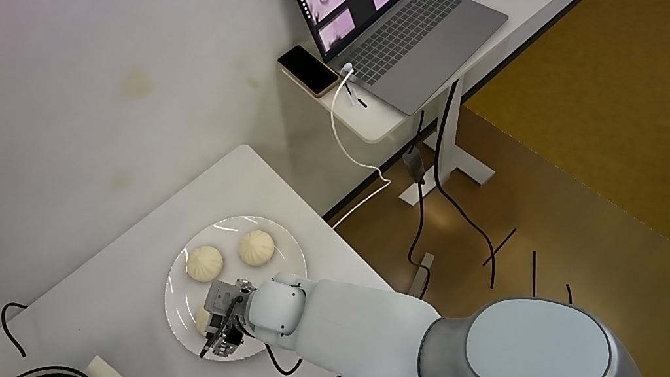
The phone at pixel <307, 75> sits 96.7 cm from the camera.
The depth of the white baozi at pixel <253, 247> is 90.0 cm.
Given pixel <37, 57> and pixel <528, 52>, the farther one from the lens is pixel <528, 52>.
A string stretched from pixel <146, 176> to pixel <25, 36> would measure 39.2 cm.
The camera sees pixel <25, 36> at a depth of 64.0 cm.
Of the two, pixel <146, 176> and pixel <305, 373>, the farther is pixel <146, 176>.
